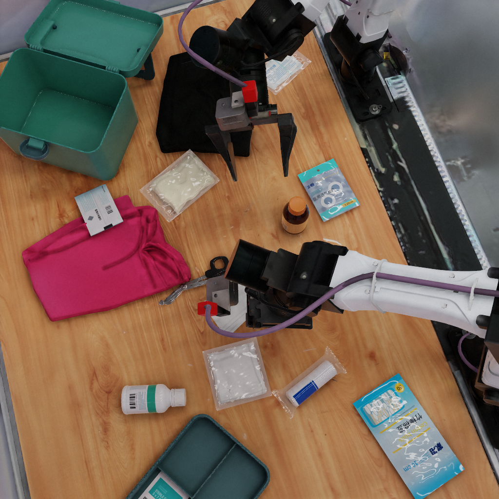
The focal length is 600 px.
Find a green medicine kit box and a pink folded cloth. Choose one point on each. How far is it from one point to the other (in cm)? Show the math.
Green medicine kit box: pixel (91, 103), depth ≈ 115.7 cm
Pink folded cloth: pixel (61, 277), depth ≈ 103.6 cm
Offset across the image ≈ 32.8 cm
Depth offset = 115.7 − 103.6 = 12.1 cm
Straight-line distance = √(offset across the image² + depth offset²) = √(32.8² + 12.1²) = 35.0 cm
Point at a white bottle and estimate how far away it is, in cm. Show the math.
Position in the image: (149, 400)
Edge pixels: (121, 400), (171, 397)
Span in pixels = √((171 − 121)² + (400 − 397)²) = 50 px
Physical span ≈ 7.9 cm
Distance from the camera = focal length × physical span / span in pixels = 600 × 7.9 / 50 = 94.8 cm
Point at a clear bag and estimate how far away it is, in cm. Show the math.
Position in the image: (184, 172)
Edge pixels: (153, 206), (204, 164)
Span in pixels = √((204 − 153)² + (206 − 164)²) = 66 px
Physical span ≈ 12.1 cm
Distance from the camera = focal length × physical span / span in pixels = 600 × 12.1 / 66 = 110.0 cm
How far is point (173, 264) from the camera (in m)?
1.042
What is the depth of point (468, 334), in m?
1.000
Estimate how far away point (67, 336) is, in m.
1.030
